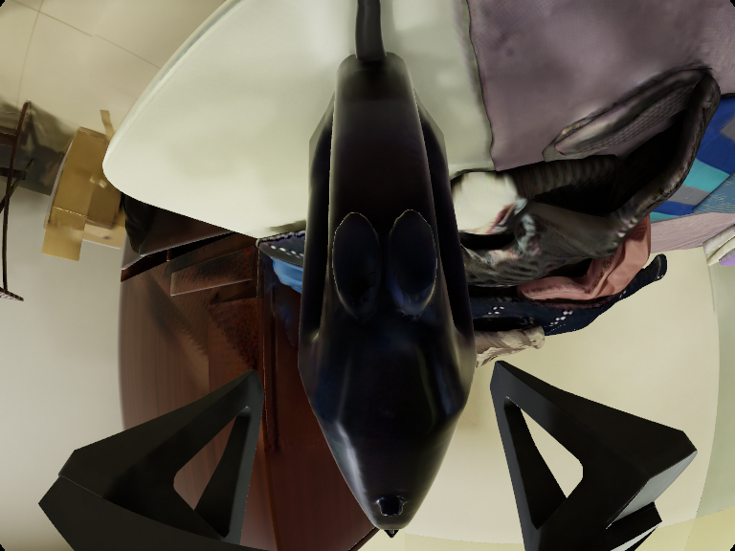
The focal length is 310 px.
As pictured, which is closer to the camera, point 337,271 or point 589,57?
point 337,271

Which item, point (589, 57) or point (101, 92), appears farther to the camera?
point (101, 92)

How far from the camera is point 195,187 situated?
258 mm

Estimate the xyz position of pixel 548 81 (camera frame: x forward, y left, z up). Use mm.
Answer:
(134, -103, 110)

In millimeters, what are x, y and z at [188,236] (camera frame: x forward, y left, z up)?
(537, 347, 75)

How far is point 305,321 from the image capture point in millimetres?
136

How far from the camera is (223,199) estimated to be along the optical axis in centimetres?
28.9

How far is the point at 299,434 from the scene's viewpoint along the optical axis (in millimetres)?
457

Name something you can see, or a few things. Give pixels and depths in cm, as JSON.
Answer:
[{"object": "black iron", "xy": [391, 216], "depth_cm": 8.4}]

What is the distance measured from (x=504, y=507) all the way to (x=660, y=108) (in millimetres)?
878

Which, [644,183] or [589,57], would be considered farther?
[644,183]

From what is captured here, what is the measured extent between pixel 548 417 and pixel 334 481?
1.886 ft

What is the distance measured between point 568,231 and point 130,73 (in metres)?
1.300

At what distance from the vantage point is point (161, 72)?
0.435 ft

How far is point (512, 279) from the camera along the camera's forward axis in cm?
28.2

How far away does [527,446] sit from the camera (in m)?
0.085

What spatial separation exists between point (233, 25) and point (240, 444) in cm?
17.7

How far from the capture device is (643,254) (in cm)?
19.9
